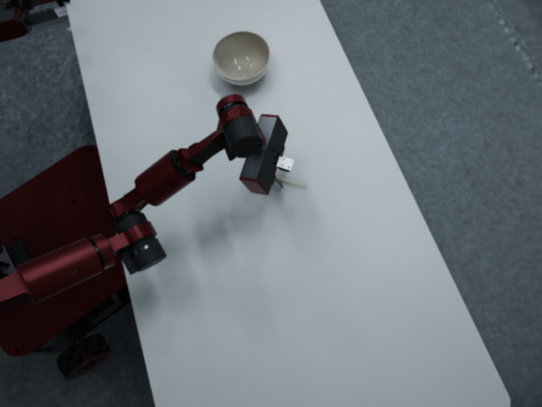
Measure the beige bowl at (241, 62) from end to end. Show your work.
Actual size ≈ 15.1 cm
Edges: (212, 57), (270, 57)
Apparent size = 270 − 212 = 58 px
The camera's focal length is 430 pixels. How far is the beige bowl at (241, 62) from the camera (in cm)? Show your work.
Depth = focal length × actual size ÷ apparent size = 430 × 15.1 ÷ 58 = 111.9 cm
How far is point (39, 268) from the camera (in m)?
0.733
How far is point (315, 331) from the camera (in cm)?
94.2
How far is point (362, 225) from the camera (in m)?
1.008
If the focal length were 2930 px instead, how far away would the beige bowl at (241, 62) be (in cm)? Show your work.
Depth = focal length × actual size ÷ apparent size = 2930 × 15.1 ÷ 58 = 762.8 cm
